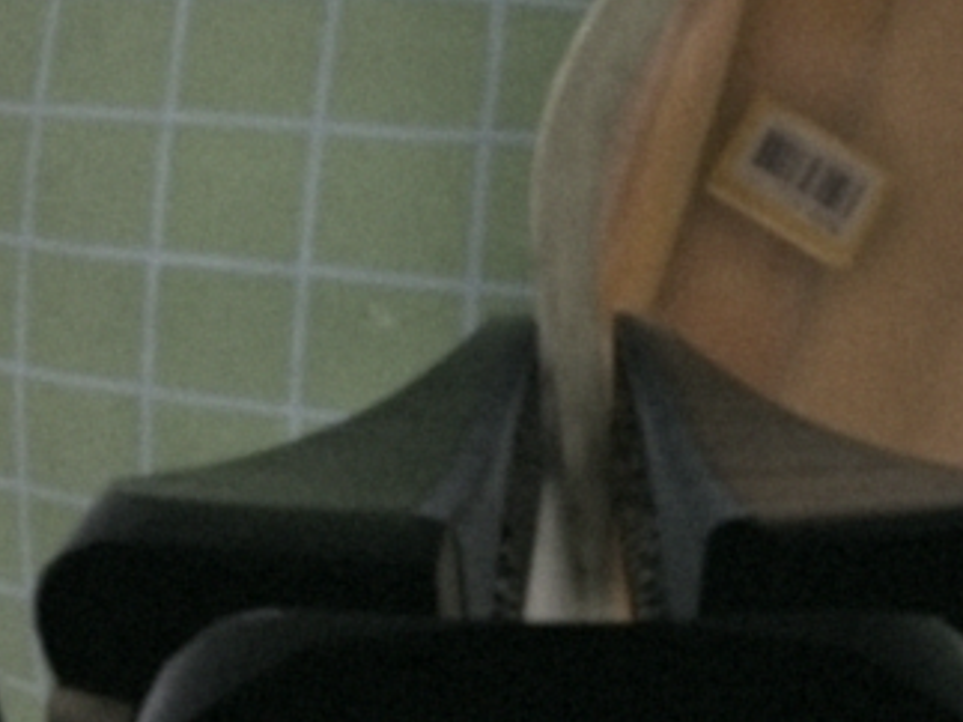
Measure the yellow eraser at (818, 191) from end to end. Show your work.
Real span ≈ 3.3 cm
Endpoints: (731, 140), (870, 223)
Span in the image = √((870 − 731)² + (223 − 140)²) = 162 px
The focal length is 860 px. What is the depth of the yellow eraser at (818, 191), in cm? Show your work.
Distance from the camera = focal length × real span / span in the image = 860 × 3.3 / 162 = 17.5 cm
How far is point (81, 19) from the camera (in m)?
0.230
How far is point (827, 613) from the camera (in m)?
0.016
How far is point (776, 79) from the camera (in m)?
0.187
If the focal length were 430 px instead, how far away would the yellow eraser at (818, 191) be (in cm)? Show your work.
Distance from the camera = focal length × real span / span in the image = 430 × 3.3 / 162 = 8.8 cm
